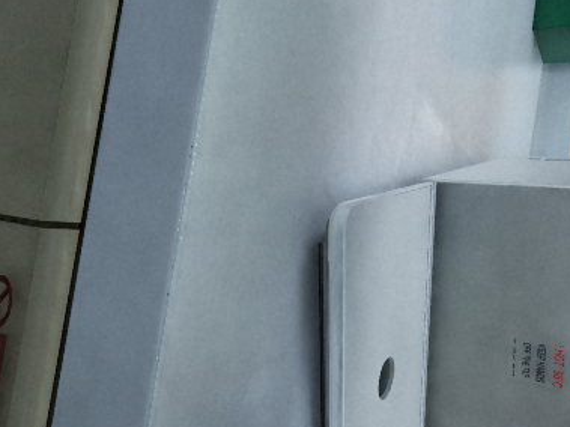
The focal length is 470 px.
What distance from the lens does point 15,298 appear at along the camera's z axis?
20.6 centimetres

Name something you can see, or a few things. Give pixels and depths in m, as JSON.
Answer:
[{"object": "drip tray", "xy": [331, 387], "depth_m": 0.184}]

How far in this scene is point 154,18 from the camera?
160mm

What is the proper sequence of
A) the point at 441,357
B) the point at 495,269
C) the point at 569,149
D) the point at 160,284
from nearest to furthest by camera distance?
the point at 160,284, the point at 495,269, the point at 441,357, the point at 569,149

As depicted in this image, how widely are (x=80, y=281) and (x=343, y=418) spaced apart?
4.37 inches

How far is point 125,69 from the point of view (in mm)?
165

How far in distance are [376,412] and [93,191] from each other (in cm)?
15.2

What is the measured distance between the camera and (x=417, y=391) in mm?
255

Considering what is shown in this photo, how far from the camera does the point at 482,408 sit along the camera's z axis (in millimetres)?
250

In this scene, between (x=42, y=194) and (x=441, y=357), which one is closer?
(x=42, y=194)

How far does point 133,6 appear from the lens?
6.62 inches

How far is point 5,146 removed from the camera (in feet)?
0.750

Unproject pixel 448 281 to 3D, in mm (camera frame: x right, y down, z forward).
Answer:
(90, 38, 252)

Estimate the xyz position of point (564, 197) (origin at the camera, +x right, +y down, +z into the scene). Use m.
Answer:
(0.131, -0.007, 0.214)

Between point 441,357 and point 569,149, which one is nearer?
point 441,357

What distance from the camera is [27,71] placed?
227 millimetres

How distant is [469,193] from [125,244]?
0.561ft

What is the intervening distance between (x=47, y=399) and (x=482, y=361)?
0.707 ft
